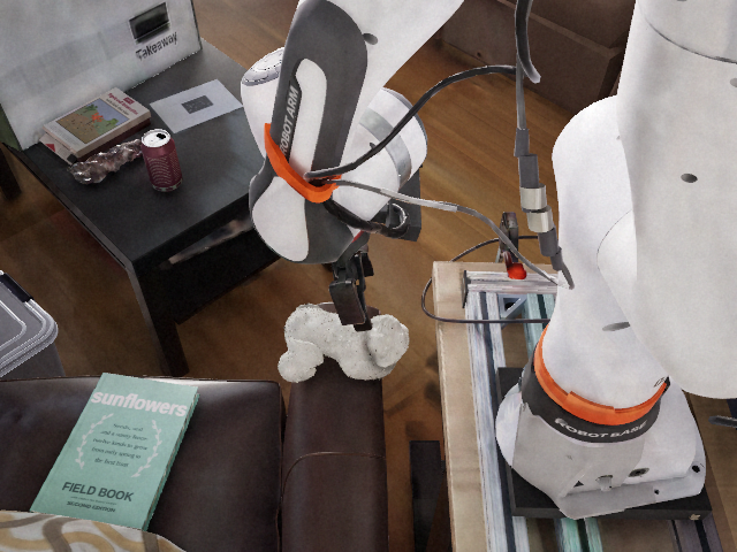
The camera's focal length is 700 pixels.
How far apart are the spot at pixel (364, 538) and the white paper card at (195, 107) in real space, point to point? Answer in cm. Return JSON. -> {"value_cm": 115.3}
Find the difference in distance from the camera, the green book at (108, 441) versus the spot at pixel (699, 211). Answer in cm. Return JSON. -> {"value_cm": 64.4}
How far off is the crumpled packet at (90, 168) from the white stuffed toy at (305, 339)? Answer in cm. Return JSON. -> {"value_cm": 78.8}
From this vantage point, how far off is the white stuffed toy at (305, 339)? Answer in cm. Return JSON. -> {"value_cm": 93.6}
Does the camera see the spot at pixel (364, 538) at a greater distance than the crumpled packet at (90, 168)? Return JSON. -> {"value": false}
Let me know the depth of the red soda can at (154, 160). Answer in cm. Return JSON. -> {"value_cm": 139.6}
Which of the white paper card at (195, 107) and the spot at pixel (476, 265) is the camera farther from? Return JSON. -> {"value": "white paper card at (195, 107)"}
